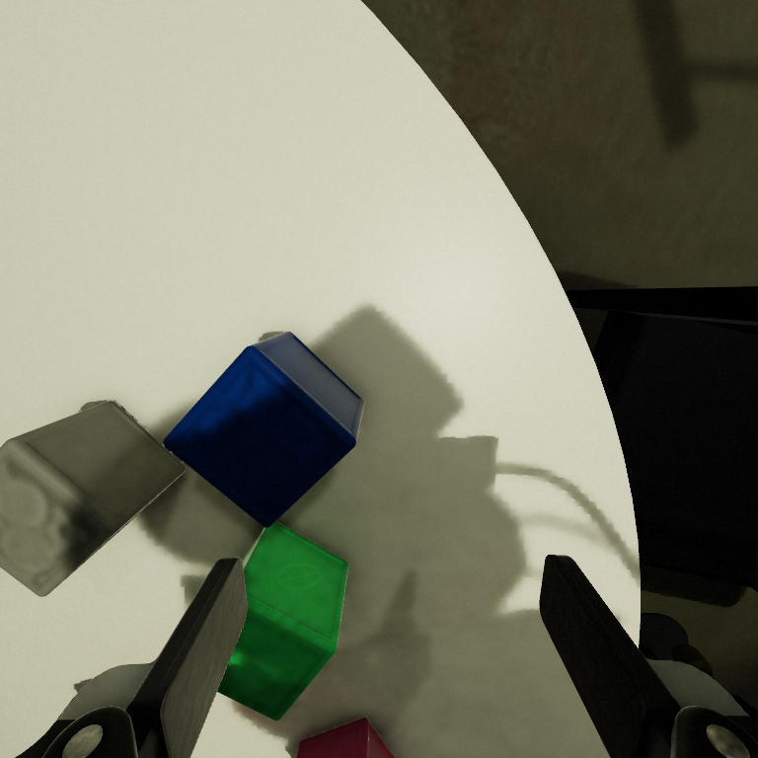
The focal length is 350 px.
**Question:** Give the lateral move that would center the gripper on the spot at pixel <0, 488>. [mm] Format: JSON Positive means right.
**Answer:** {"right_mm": -151}

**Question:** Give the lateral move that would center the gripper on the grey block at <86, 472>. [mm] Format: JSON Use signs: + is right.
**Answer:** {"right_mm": -126}

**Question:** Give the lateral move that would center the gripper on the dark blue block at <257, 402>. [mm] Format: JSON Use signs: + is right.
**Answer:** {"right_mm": -48}

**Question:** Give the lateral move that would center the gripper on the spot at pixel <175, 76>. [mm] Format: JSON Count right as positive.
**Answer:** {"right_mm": -90}

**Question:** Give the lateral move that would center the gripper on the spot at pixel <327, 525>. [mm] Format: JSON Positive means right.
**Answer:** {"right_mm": -33}

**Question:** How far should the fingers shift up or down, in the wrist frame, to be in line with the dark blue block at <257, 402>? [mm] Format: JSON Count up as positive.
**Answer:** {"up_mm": 43}

